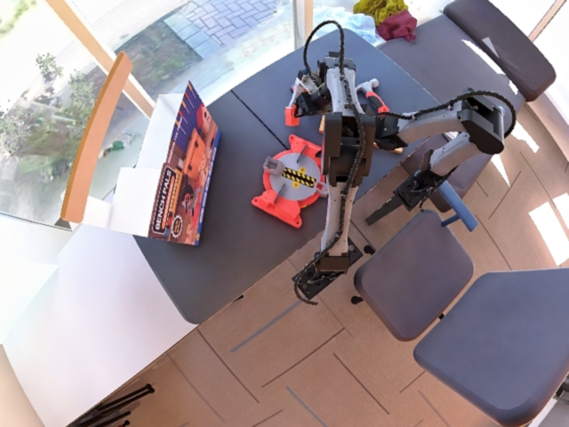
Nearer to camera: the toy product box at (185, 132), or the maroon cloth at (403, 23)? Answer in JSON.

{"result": "toy product box"}

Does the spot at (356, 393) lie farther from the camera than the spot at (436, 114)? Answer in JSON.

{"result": true}

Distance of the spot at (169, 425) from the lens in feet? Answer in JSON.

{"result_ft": 4.2}

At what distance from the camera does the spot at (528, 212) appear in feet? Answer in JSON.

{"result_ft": 4.7}

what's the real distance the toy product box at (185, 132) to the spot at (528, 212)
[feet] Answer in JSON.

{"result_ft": 7.4}

